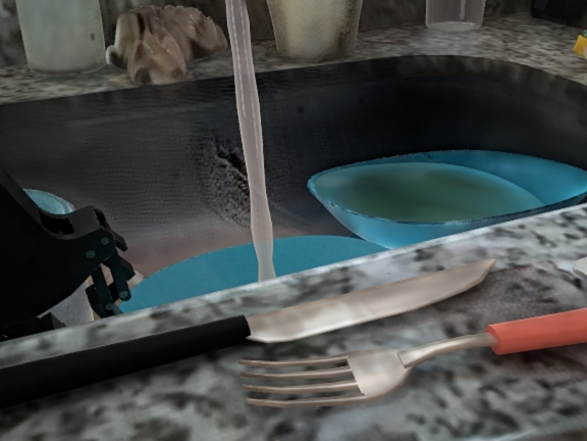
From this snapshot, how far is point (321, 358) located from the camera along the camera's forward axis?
0.707ft

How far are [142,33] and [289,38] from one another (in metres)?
0.129

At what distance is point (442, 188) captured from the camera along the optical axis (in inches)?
22.22

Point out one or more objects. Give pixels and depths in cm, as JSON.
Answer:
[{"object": "brown rag", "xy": [168, 42], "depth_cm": 54.3}, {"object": "orange handled fork", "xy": [383, 363], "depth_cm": 21.1}, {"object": "black handled knife", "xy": [390, 296], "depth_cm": 24.1}]

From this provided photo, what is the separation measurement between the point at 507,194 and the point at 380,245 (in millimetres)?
144

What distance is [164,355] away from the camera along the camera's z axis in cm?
21.4

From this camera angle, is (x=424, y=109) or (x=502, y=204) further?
(x=424, y=109)

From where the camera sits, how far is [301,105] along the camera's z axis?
584 mm

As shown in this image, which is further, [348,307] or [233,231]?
[233,231]

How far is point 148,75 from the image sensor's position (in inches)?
20.69

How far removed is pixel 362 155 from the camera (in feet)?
2.053

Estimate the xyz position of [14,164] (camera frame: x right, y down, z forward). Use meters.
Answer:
(-0.216, -0.043, 0.512)

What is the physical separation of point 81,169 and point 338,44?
250 mm

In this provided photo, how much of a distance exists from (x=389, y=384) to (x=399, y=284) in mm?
55

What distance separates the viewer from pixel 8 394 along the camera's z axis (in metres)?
0.200

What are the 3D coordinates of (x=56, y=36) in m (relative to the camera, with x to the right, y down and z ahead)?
(-0.194, -0.151, 0.538)

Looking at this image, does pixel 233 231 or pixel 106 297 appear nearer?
pixel 106 297

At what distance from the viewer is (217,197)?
1.924 ft
